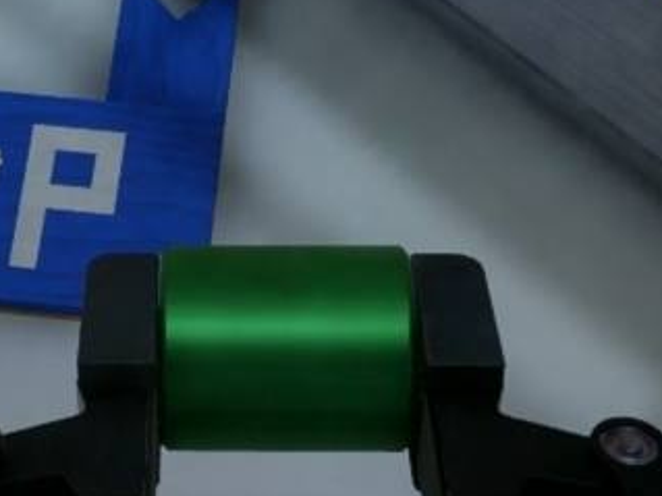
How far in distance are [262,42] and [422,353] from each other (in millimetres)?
172

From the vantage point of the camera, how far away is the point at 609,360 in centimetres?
30.1

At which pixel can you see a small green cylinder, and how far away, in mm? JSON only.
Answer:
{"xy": [241, 339], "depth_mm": 162}

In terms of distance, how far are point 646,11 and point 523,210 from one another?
4.8 centimetres

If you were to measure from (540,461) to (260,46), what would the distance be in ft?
0.604

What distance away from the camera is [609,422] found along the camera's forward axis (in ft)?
0.502

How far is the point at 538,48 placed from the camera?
0.313 meters

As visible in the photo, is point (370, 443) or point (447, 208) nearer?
point (370, 443)

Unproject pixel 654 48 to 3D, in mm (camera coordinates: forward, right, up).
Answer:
(314, 64, 40)

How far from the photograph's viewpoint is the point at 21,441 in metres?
0.151

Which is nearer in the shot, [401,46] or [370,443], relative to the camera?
[370,443]

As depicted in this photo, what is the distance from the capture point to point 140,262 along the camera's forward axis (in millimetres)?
168

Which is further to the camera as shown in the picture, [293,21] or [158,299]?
[293,21]

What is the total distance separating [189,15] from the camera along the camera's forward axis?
1.035ft

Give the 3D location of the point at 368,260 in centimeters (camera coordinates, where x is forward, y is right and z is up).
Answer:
(16.8, 0.4, -0.1)

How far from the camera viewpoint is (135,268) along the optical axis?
167 millimetres

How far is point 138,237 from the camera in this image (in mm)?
295
